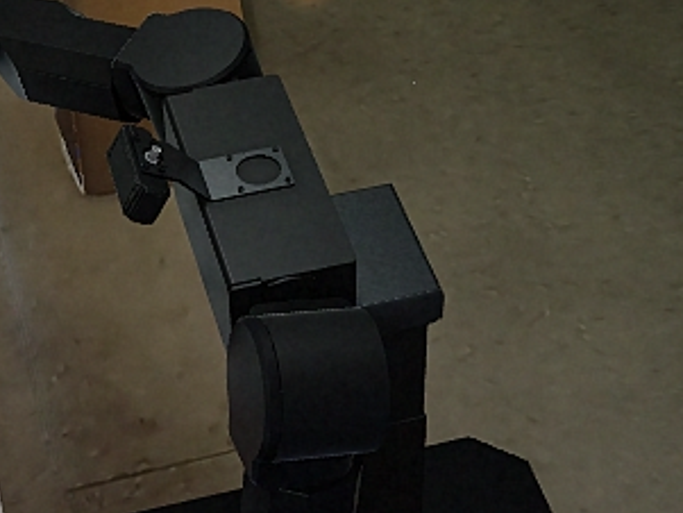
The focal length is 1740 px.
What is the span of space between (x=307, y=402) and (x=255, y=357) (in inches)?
2.17

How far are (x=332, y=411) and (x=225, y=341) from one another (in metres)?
0.171

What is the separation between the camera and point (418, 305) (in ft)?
5.223

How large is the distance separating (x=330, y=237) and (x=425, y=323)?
0.183 metres

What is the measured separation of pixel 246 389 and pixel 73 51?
1.570ft

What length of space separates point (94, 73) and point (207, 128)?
0.195 meters

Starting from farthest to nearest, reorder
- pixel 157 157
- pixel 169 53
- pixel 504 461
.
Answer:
1. pixel 504 461
2. pixel 169 53
3. pixel 157 157

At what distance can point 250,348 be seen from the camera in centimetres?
139.0

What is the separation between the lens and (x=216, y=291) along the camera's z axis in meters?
1.506

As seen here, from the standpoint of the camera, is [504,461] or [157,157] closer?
[157,157]

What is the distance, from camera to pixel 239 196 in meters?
1.506

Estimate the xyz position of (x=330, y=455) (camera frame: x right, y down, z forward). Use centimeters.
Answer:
(-0.9, 16.1, 141.9)

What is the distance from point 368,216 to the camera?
1658 millimetres

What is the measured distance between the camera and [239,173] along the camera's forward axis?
60.17 inches

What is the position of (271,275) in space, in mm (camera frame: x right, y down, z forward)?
(-58, 16, 1439)

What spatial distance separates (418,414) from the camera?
5.643 ft

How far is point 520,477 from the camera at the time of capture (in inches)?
92.22

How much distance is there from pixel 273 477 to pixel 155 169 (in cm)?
27.8

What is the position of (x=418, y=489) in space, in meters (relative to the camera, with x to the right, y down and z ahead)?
(0.079, 0.239, 1.801)

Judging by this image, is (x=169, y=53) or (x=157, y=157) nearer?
(x=157, y=157)

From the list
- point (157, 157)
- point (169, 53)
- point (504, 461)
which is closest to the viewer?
point (157, 157)

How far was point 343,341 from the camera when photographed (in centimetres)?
139.3
